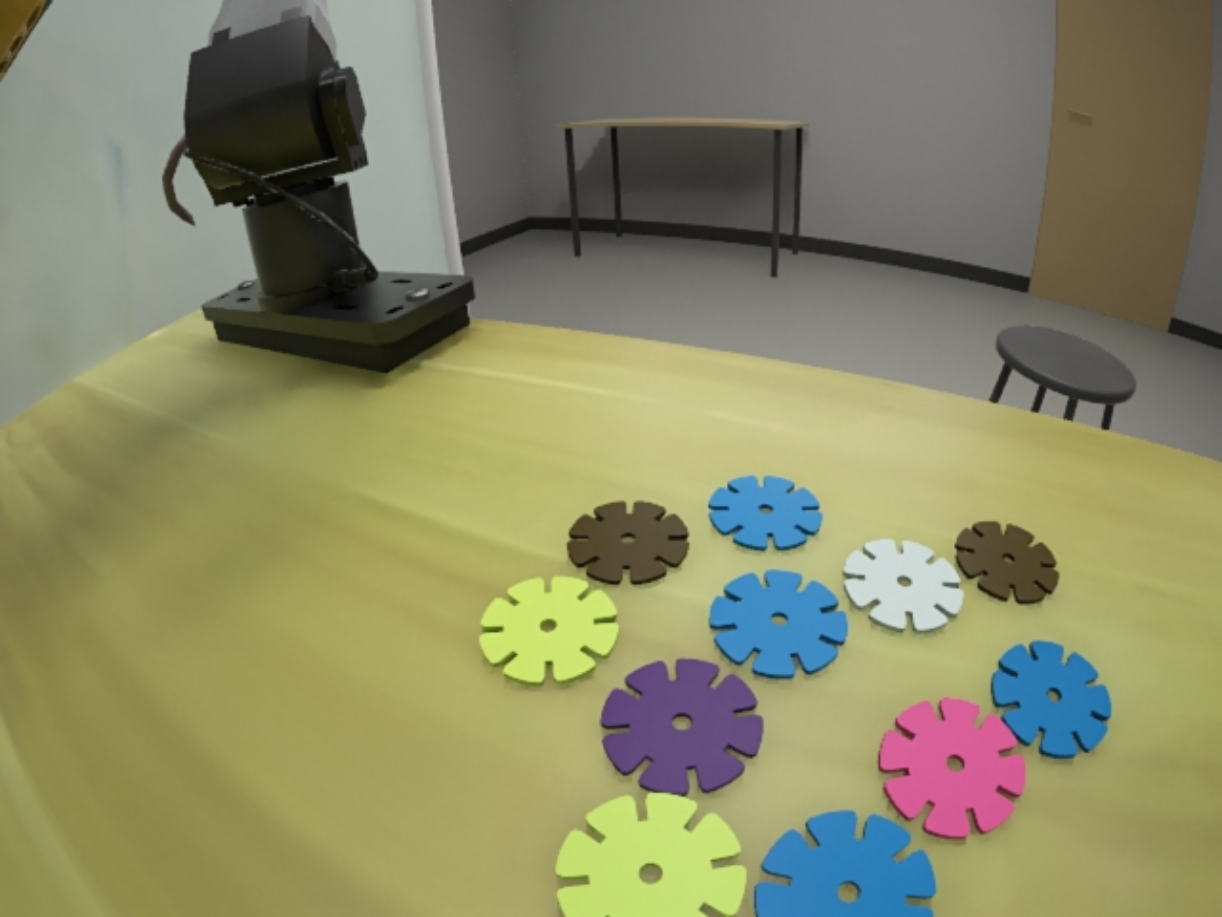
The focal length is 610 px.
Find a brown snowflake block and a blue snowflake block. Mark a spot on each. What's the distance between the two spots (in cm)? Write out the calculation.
Brown snowflake block: pixel (606, 532), depth ≈ 16.5 cm
Blue snowflake block: pixel (778, 524), depth ≈ 16.3 cm
Offset in the image plane ≈ 4.8 cm
Depth offset = 16.5 - 16.3 = 0.2 cm
Distance = √(offset in the image plane² + depth offset²) = √(4.8² + 0.2²) = 4.8 cm
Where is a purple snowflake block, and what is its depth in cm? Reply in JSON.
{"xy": [659, 713], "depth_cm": 11.6}
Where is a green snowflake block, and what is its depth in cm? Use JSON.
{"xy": [678, 872], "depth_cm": 8.7}
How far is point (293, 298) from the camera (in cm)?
28.0
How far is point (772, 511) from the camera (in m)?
0.17
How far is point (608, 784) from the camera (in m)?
0.10
